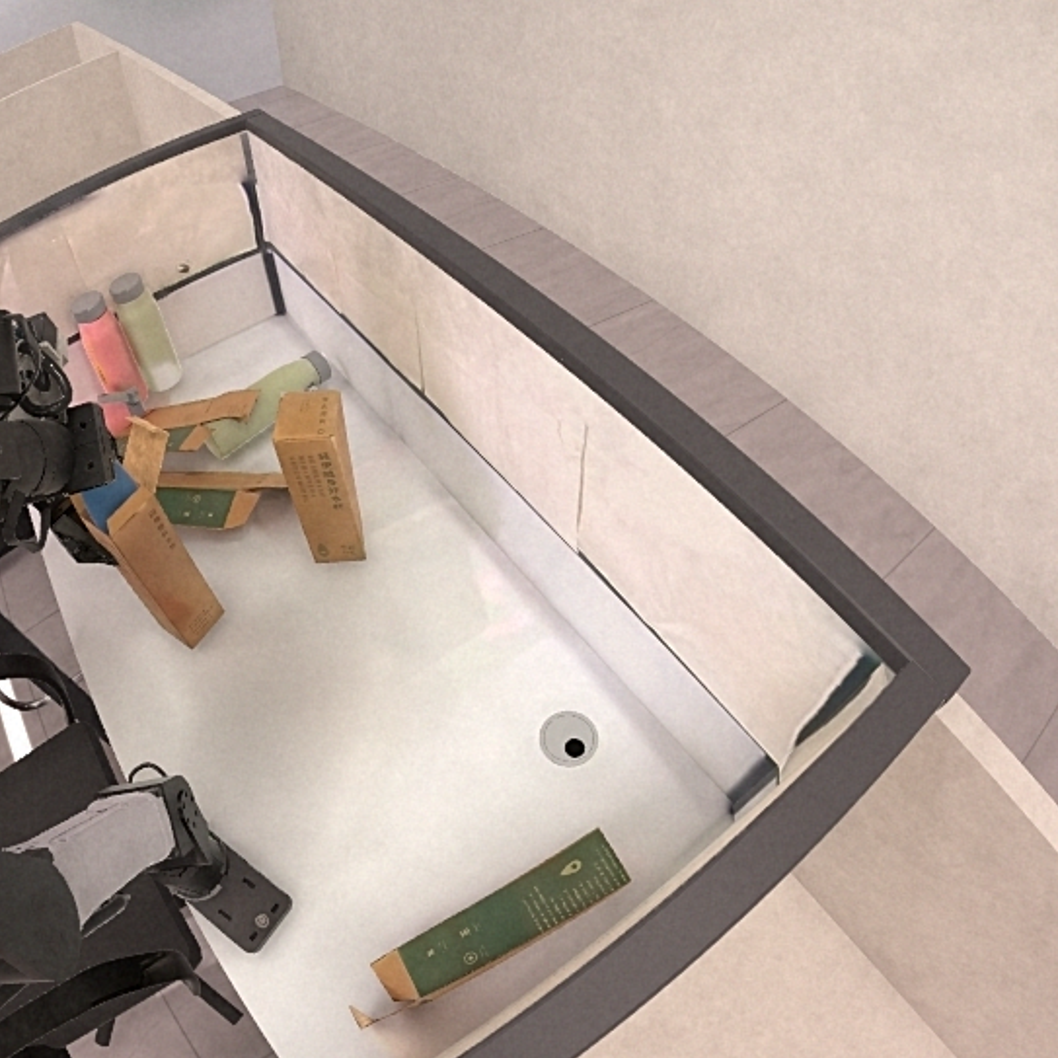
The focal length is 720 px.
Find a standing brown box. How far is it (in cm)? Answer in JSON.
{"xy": [302, 435], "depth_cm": 63.9}
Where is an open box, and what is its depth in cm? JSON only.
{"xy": [546, 883], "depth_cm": 56.7}
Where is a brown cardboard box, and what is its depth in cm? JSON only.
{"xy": [184, 593], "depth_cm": 69.0}
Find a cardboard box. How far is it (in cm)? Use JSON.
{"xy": [176, 419], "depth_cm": 86.3}
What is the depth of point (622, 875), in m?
0.571
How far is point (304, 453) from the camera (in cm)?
65.3
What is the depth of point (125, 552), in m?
0.592
